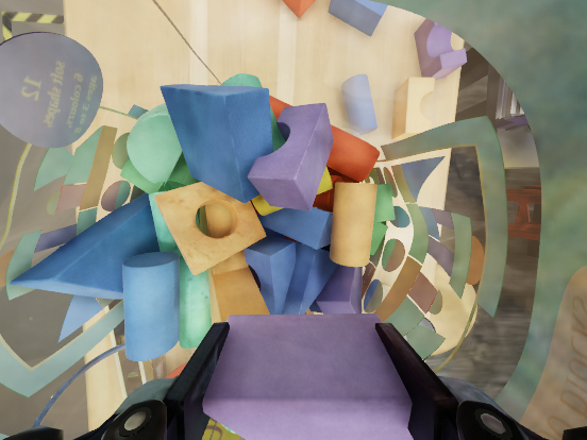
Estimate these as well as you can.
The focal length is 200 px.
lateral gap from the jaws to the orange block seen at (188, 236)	0.091m to the left.
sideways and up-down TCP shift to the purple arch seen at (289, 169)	0.006m to the left; 0.084m up.
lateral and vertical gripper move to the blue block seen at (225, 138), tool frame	0.047m to the left; 0.103m up.
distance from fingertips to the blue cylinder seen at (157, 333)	0.130m.
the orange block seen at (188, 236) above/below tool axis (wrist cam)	0.035m up.
